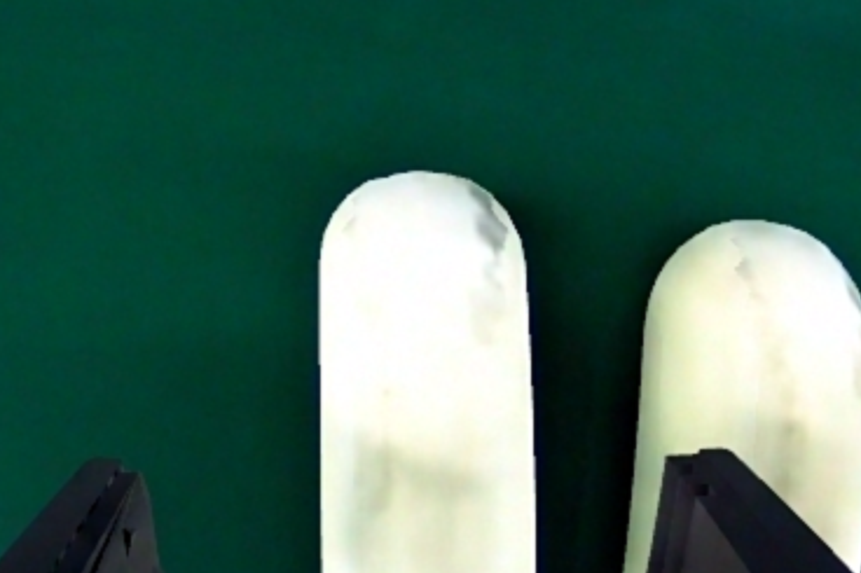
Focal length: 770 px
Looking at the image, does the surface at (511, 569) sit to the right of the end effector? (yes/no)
yes
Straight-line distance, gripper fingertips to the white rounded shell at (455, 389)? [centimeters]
2.6 cm
